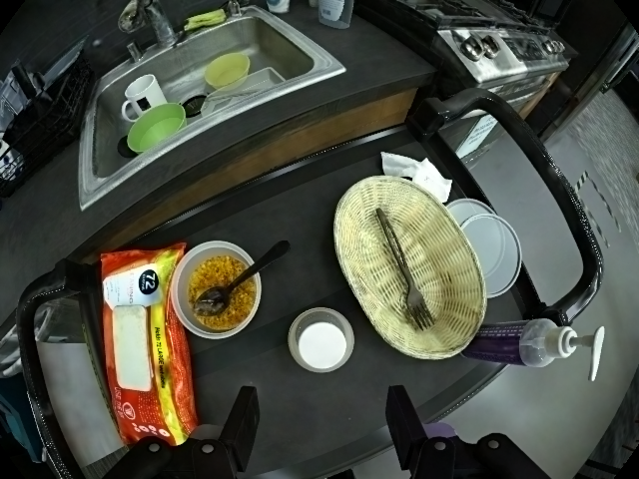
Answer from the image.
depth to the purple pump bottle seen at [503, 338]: 203mm
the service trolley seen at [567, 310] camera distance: 239mm
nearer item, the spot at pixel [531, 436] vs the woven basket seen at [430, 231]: the woven basket seen at [430, 231]
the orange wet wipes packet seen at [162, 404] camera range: 229mm
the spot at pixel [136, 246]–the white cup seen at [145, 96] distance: 387mm
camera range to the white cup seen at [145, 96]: 455mm
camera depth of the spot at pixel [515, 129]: 291mm
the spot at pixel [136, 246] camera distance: 341mm
